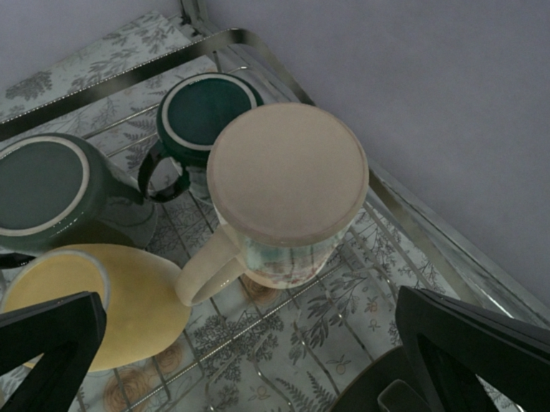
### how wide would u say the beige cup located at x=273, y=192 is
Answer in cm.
6.1 cm

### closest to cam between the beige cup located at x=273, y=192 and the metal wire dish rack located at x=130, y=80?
The beige cup

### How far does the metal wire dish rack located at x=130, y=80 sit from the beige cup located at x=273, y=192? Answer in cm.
17.6 cm

